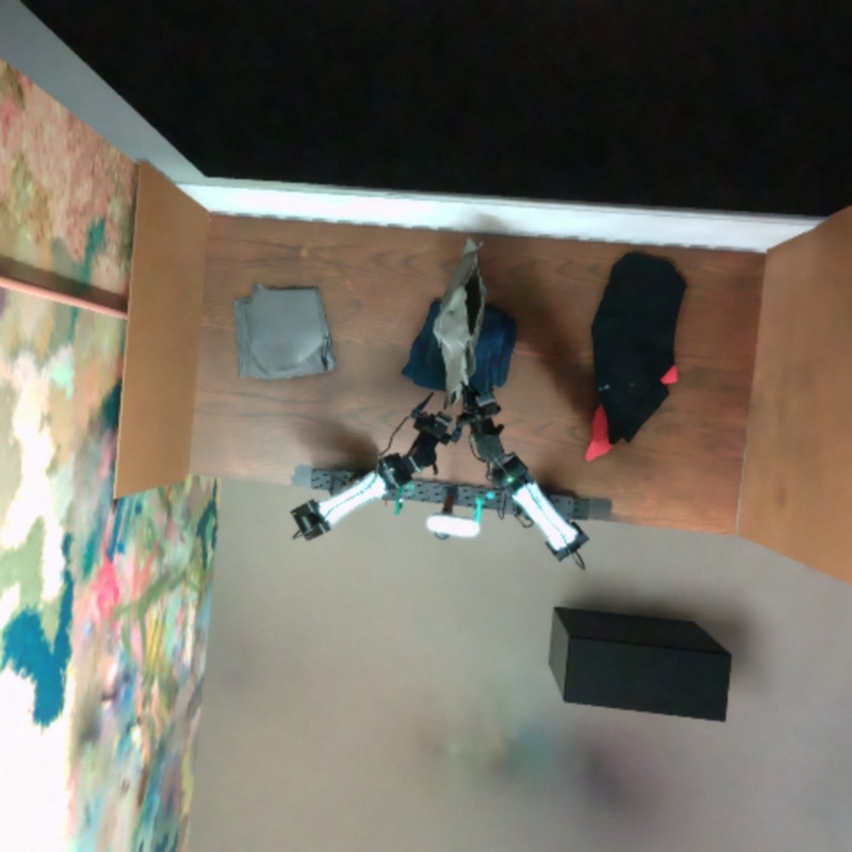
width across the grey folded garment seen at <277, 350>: 0.9 feet.
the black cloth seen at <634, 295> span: 1.7 feet.
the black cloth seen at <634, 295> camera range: 8.6 feet.
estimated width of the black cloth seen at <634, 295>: 0.7 feet.
